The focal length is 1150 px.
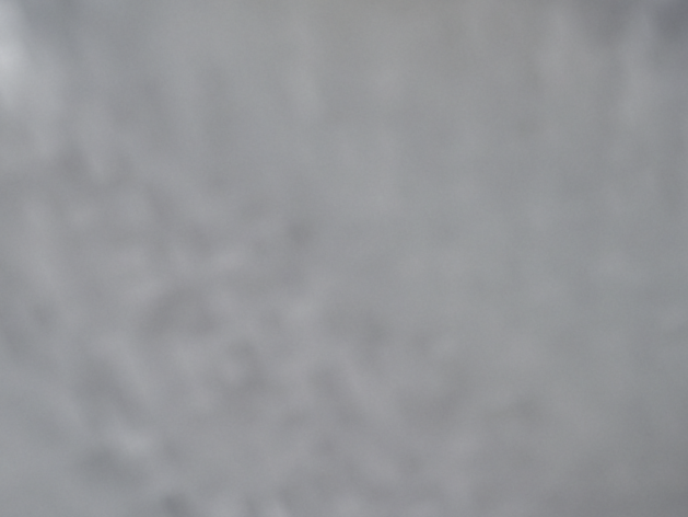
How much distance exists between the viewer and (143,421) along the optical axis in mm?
60

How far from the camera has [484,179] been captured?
5.8 cm

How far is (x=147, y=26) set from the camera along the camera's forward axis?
0.054 meters

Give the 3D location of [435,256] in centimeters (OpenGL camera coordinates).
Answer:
(0.5, 0.0, -5.9)

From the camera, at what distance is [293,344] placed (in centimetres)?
6.0

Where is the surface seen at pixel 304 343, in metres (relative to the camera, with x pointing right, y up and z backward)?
(-0.002, -0.004, -0.060)

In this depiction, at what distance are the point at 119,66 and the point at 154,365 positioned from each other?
1.6 cm

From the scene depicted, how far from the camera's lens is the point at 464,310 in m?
0.060

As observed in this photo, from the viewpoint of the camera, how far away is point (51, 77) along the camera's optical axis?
5.4 centimetres

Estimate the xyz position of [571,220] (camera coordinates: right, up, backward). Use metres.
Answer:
(0.011, 0.002, -0.059)

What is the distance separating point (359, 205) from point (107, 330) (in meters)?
0.014

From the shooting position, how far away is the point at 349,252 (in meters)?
0.058

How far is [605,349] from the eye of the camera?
0.202 feet

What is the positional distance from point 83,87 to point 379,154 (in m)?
0.015

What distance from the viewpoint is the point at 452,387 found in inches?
2.42
